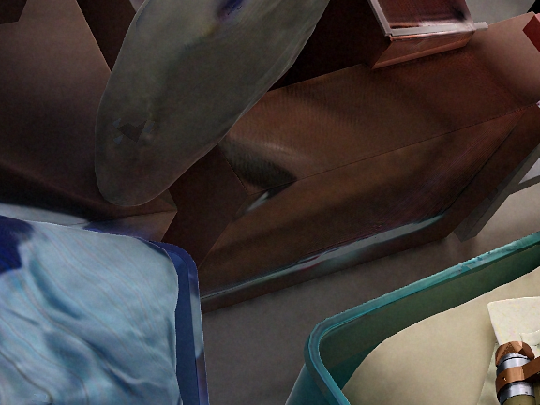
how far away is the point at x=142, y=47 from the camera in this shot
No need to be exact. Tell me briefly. Approximately 11 feet.
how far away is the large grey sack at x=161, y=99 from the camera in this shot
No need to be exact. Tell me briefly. Approximately 11 feet.
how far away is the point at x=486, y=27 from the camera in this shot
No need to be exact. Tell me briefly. Approximately 13 feet.
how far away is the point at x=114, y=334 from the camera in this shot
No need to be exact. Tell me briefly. Approximately 11 feet.
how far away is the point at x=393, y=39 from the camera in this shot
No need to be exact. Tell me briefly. Approximately 13 feet.
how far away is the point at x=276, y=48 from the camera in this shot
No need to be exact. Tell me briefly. Approximately 12 feet.
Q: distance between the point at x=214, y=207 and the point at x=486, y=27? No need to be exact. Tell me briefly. I get 2 feet.
